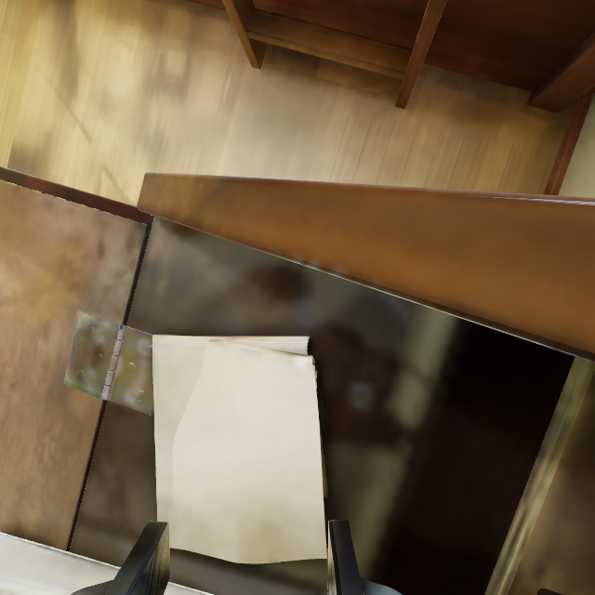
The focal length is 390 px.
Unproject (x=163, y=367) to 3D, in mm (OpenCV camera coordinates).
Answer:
(-70, 37, 206)

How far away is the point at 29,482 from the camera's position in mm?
234

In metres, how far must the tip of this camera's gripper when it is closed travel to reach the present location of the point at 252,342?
0.09

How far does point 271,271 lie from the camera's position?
202 millimetres

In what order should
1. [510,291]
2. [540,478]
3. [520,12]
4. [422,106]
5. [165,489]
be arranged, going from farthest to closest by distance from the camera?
[422,106]
[520,12]
[165,489]
[540,478]
[510,291]

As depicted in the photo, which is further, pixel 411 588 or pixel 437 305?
pixel 411 588

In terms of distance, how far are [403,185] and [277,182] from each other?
3.111 feet

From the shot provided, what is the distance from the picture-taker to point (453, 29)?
80.1cm

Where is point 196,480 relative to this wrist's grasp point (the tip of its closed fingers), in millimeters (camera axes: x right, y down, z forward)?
(-37, 11, 68)

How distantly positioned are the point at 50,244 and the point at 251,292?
12.2 cm

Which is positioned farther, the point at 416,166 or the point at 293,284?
the point at 416,166

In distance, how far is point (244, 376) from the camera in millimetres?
200

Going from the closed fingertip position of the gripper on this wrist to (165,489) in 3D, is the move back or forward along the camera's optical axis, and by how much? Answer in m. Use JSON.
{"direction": "forward", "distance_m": 0.073}

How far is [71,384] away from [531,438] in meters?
0.25

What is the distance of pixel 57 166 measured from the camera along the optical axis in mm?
1077

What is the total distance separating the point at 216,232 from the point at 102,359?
137mm

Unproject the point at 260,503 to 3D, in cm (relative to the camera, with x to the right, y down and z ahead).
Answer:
(-1.9, 10.5, 20.2)

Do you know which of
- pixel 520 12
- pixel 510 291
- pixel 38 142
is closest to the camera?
pixel 510 291

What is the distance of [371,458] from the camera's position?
7.99 inches

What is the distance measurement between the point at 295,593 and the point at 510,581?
110 millimetres

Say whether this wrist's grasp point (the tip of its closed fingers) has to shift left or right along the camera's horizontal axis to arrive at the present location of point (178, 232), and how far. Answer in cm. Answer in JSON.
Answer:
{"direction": "left", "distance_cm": 4.6}

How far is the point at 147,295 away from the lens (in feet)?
0.69

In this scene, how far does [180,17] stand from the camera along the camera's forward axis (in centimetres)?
101.1

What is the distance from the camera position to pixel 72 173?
1.07m

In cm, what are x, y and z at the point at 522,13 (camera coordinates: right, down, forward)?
(40.2, -50.8, 70.5)

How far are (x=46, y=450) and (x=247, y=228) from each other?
0.690ft

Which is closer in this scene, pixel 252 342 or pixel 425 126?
pixel 252 342
